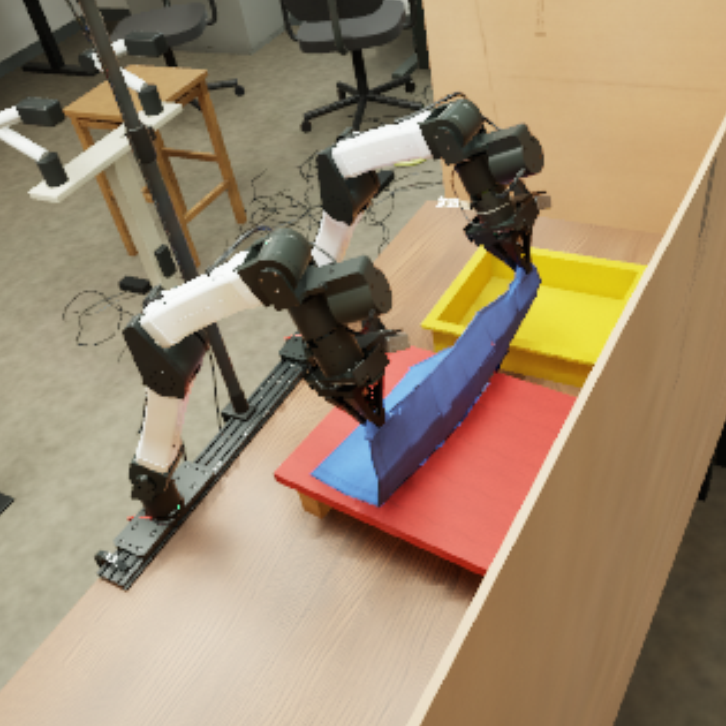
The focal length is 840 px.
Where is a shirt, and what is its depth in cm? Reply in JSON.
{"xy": [388, 457], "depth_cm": 115.7}
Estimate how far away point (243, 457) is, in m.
1.539
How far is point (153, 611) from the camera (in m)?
1.323
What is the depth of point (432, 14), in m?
1.746
